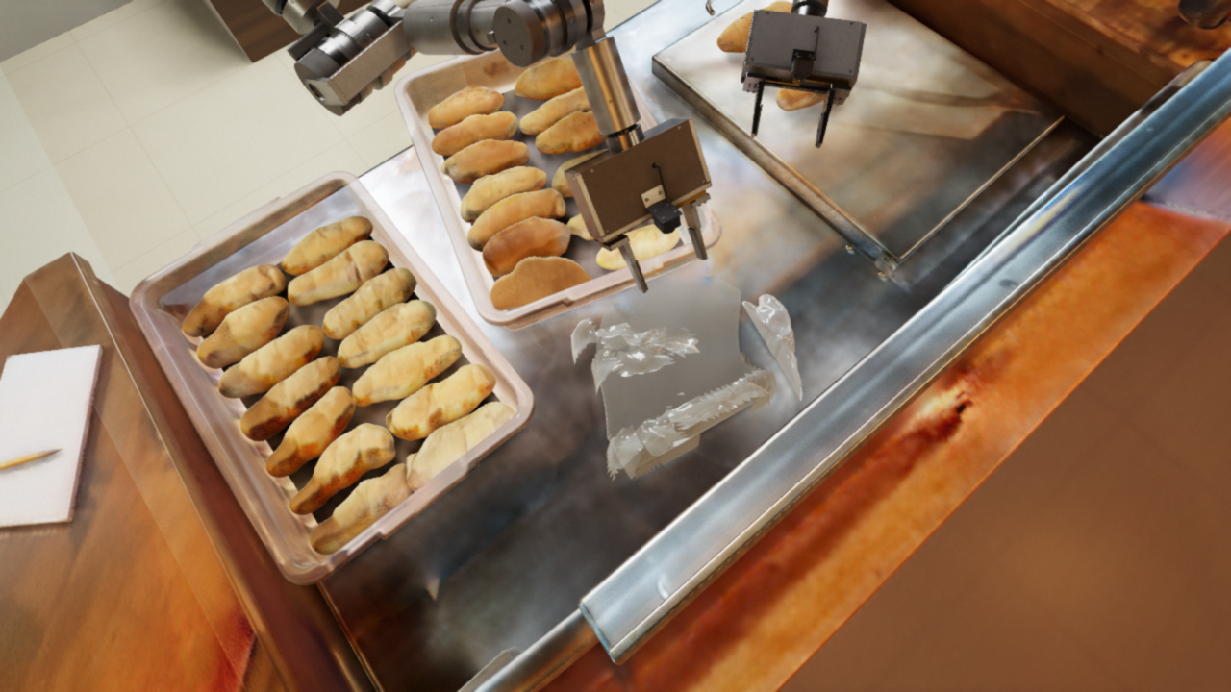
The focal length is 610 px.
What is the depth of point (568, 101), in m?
1.012
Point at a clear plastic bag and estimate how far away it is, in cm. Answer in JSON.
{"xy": [665, 350], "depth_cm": 84.7}
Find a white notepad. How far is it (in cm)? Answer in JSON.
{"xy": [29, 413], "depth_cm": 68.4}
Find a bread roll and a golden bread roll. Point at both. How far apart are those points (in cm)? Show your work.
Bread roll: at (328, 476), depth: about 76.2 cm
Golden bread roll: at (546, 200), depth: about 92.3 cm
Difference across the image: about 46.4 cm
Depth difference = 92.3 - 76.2 = 16.1 cm
Distance = sqrt(difference across the image^2 + depth difference^2) = sqrt(46.4^2 + 16.1^2) = 49.1 cm
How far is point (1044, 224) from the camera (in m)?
0.500
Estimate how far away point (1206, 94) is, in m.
0.552
